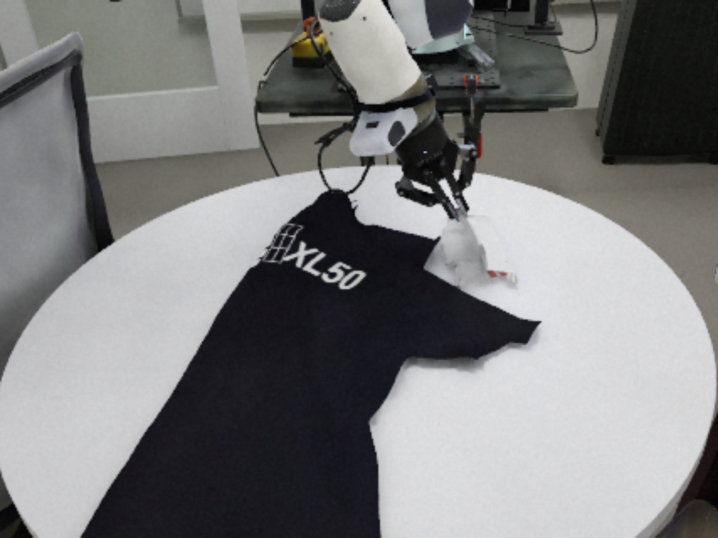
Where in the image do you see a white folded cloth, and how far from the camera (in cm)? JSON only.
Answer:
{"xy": [461, 244], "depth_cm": 112.6}

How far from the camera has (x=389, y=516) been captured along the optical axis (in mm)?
737

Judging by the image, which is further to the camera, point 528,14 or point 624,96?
point 624,96

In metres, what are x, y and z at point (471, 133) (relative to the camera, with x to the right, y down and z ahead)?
(0.206, -0.247, 1.353)

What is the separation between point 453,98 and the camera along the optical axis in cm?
135.6

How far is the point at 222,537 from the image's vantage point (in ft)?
2.348

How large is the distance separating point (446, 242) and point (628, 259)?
0.267m

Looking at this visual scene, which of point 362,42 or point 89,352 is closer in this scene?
point 362,42

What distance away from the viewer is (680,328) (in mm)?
940

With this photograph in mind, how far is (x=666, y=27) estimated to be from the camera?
2624 millimetres

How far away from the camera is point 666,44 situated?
8.693 ft

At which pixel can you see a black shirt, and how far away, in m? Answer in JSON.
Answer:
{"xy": [296, 379], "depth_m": 0.898}

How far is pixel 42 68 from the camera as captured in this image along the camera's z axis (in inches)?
38.21

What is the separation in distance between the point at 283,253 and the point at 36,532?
509mm

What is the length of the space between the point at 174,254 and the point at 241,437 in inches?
17.25

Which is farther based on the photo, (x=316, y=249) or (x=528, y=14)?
(x=528, y=14)

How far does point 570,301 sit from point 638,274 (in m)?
0.120

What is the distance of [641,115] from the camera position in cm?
278.2

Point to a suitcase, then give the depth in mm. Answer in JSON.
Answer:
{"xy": [663, 46], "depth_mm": 2654}

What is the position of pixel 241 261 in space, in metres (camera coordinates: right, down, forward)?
(-0.180, -0.012, 1.146)
